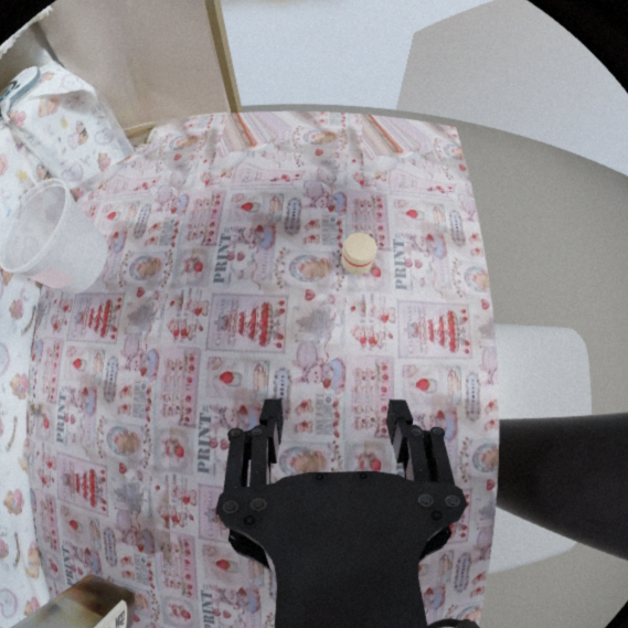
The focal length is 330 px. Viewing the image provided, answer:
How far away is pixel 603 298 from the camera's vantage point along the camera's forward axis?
0.813 meters

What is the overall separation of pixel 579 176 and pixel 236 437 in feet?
5.029

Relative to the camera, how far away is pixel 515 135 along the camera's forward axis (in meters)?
1.018

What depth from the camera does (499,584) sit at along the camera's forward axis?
1.899ft

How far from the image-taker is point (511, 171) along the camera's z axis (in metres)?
0.954

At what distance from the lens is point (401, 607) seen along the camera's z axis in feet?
0.212

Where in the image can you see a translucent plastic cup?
(54, 237)

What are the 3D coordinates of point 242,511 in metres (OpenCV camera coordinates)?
(-0.026, 0.068, 0.099)

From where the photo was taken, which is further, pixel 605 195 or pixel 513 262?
pixel 605 195

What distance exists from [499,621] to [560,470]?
0.859 m

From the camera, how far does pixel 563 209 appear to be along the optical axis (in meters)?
0.914

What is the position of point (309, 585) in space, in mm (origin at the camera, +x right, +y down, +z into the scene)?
(-2, 78, 73)

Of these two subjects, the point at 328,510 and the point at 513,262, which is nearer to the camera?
the point at 328,510

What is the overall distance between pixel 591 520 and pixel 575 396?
0.452 metres

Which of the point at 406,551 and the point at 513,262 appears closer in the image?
the point at 406,551

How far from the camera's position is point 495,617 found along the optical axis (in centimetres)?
54.3

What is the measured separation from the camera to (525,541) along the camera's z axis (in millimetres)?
414
